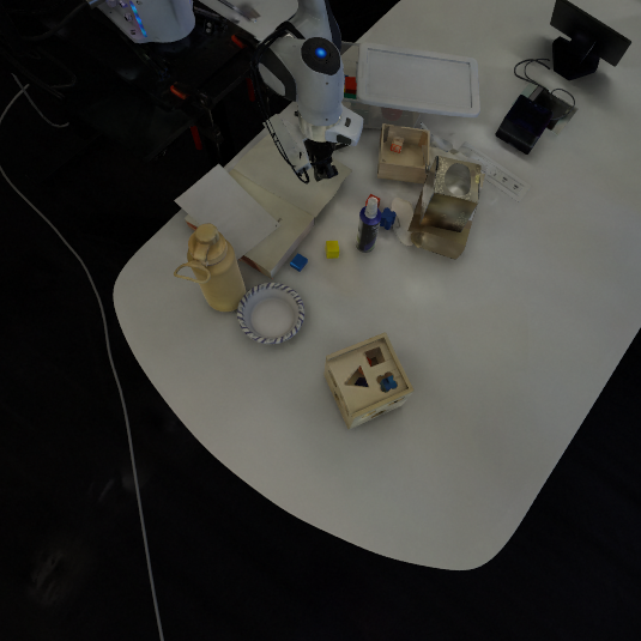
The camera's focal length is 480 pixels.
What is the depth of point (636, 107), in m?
1.560
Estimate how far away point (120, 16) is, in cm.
110.3
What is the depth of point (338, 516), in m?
1.010
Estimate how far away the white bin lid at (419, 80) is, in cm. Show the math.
Real span ≈ 33.6 cm
Edge pixels: (356, 72), (479, 89)
Span in the image = √((479 - 356)² + (89 - 72)²) = 124 px
Depth = focal length × real span / span in the image = 480 × 33.6 / 124 = 130.1 cm
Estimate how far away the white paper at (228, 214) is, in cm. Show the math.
Real span ≈ 21.4 cm
Edge pixels: (196, 182), (257, 243)
Span in the image = √((257 - 196)² + (243 - 182)²) = 86 px
Depth = focal length × real span / span in the image = 480 × 21.4 / 86 = 119.4 cm
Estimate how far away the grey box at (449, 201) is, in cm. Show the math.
Real span ≈ 16.4 cm
Edge pixels: (444, 228), (458, 160)
Span in the image = √((458 - 444)² + (228 - 160)²) = 69 px
Depth = focal length × real span / span in the image = 480 × 16.4 / 69 = 114.1 cm
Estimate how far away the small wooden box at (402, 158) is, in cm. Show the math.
Real span ≈ 14.9 cm
Edge pixels: (400, 180), (407, 127)
Span in the image = √((407 - 400)² + (180 - 127)²) = 53 px
Depth = focal length × real span / span in the image = 480 × 14.9 / 53 = 134.9 cm
